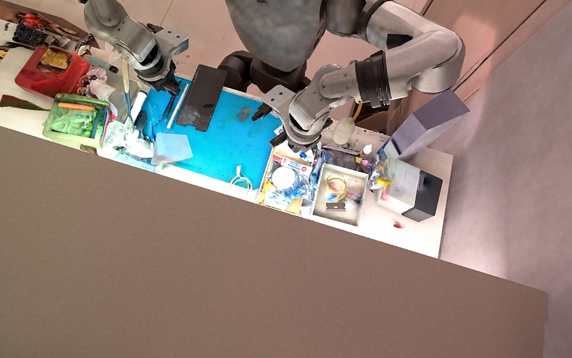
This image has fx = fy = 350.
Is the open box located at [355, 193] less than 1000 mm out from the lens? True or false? True.
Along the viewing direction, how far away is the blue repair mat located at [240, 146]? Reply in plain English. The blue repair mat located at [240, 146] has a depth from the camera of 759 mm.
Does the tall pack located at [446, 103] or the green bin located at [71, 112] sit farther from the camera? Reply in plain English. Checking the tall pack located at [446, 103] against the green bin located at [71, 112], the farther from the camera turns out to be the green bin.
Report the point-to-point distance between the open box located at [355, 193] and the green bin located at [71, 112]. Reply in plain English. The Euclidean distance from the open box located at [355, 193] to the green bin located at [71, 112] measures 581 mm.
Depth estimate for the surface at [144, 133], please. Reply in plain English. The z-distance from the camera to the surface at [144, 133] is 750 mm.
